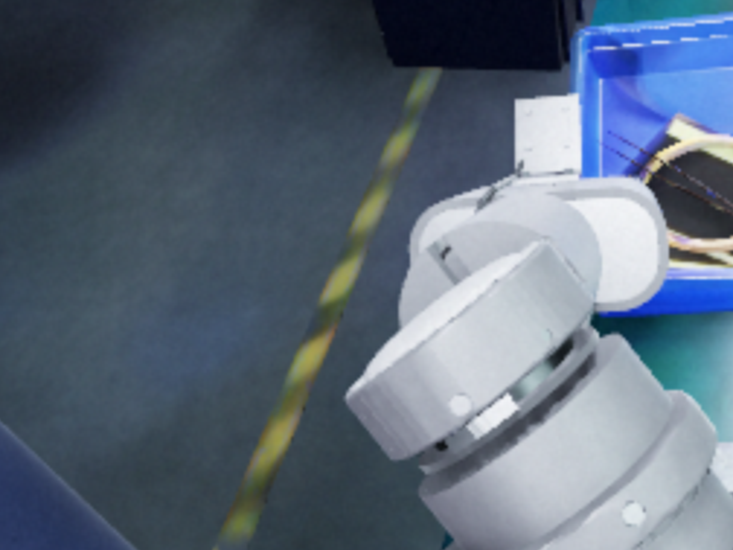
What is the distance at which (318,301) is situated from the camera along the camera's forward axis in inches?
63.86

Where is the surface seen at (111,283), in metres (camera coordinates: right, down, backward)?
(-0.444, 0.017, -1.772)

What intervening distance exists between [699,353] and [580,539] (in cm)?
36.3

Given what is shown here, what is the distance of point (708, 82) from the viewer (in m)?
0.621

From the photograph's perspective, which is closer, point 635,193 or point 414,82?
point 635,193

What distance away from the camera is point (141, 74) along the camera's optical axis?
215.8 cm

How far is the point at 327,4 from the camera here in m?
2.154

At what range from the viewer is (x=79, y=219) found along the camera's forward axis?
1904 millimetres

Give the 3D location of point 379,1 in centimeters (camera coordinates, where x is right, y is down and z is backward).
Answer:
(2.6, -49.8, -184.2)

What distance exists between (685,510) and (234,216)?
1647 mm

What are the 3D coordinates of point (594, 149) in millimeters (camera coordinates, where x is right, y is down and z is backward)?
(139, -76, -600)

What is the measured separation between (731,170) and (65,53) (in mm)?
1973

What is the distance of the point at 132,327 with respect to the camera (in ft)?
5.550

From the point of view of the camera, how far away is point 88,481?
1509 millimetres

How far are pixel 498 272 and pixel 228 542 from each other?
1.257 meters

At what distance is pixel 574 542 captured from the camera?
0.182 m

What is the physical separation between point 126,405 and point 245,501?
0.960 feet

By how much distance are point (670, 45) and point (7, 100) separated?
6.158ft

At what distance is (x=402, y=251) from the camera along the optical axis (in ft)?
5.400
